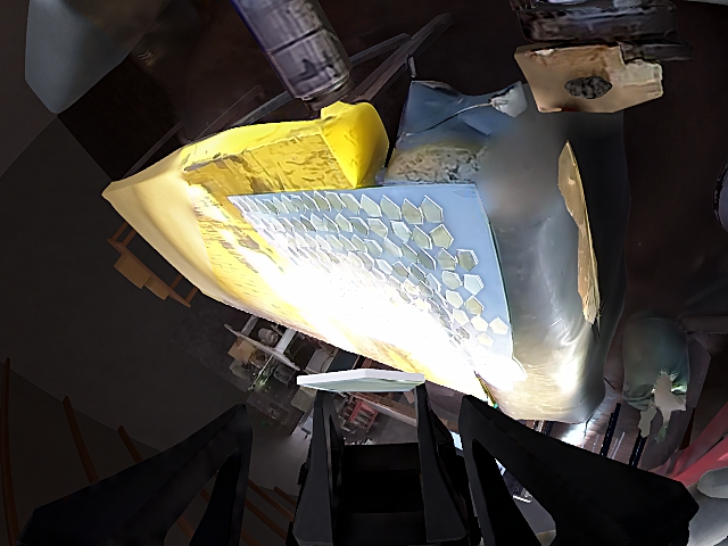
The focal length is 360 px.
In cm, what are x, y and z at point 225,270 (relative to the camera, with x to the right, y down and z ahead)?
(-69.1, -1.4, 173.5)

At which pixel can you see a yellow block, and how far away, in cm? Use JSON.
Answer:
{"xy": [226, 158], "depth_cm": 79.1}

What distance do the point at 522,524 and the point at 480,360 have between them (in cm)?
91.0

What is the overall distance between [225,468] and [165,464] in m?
0.035

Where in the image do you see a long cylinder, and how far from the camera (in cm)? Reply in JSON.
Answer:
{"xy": [304, 30], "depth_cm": 15.2}

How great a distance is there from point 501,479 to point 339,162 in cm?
58.8

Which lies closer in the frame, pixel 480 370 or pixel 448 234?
pixel 448 234

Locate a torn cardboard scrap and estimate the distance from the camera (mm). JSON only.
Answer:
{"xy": [575, 200], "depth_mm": 567}

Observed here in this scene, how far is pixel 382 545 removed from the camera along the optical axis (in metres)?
0.138

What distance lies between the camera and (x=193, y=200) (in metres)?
1.156

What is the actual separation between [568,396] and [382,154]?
34.09 inches

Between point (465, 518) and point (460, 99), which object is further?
point (460, 99)

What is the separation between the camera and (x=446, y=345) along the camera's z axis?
100.2 centimetres

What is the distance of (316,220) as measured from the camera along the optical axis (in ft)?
2.679

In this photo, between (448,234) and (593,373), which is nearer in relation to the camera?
(448,234)

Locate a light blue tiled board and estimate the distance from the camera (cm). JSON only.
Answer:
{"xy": [461, 216], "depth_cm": 57.7}

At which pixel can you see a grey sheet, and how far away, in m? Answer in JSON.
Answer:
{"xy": [532, 195], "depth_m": 0.502}

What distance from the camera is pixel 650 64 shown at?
4.88 inches

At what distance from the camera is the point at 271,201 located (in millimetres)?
863

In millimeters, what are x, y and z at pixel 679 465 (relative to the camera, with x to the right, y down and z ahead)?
(1249, 763, 911)

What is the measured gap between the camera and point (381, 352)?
4.886 feet

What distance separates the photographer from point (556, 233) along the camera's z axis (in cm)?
56.0
